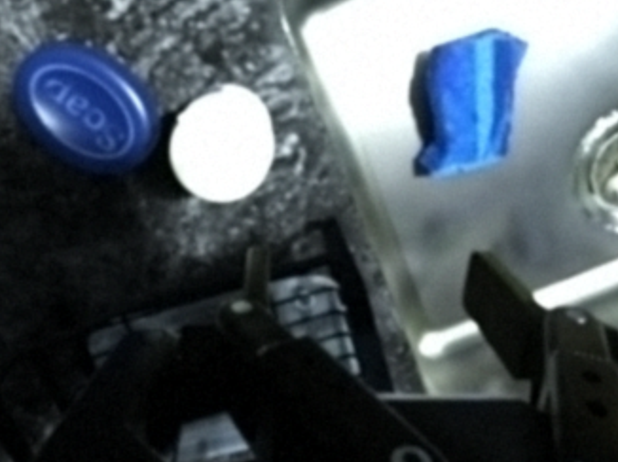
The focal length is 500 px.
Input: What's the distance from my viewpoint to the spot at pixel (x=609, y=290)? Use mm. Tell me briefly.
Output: Looks like 511 mm.
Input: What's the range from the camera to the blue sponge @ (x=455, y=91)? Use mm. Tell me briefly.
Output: Maybe 403 mm.
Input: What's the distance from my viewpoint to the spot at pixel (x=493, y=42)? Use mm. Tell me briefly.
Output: The depth is 389 mm.
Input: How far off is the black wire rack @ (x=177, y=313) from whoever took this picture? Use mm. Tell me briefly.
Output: Depth: 304 mm.
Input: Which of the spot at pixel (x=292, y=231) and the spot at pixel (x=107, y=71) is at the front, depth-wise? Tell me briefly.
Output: The closer one is the spot at pixel (x=107, y=71).
